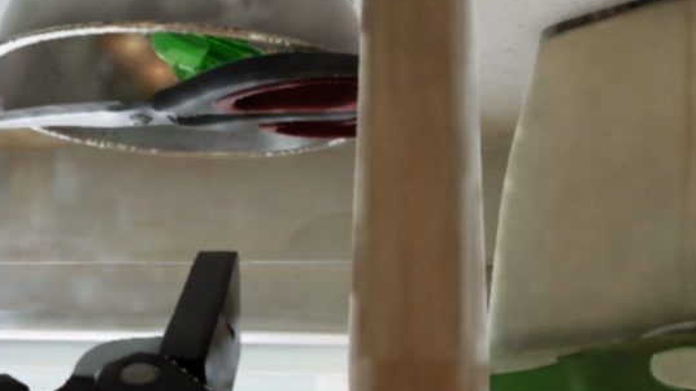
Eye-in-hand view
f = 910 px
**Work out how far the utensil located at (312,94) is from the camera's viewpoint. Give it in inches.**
around 15.4 in

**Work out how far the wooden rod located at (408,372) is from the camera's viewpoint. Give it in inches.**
around 9.3 in

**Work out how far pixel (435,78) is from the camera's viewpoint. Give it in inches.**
around 10.0 in

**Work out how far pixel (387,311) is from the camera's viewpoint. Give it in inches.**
around 9.5 in

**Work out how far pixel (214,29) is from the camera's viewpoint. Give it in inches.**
around 13.3 in

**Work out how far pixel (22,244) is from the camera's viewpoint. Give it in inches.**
around 31.5 in

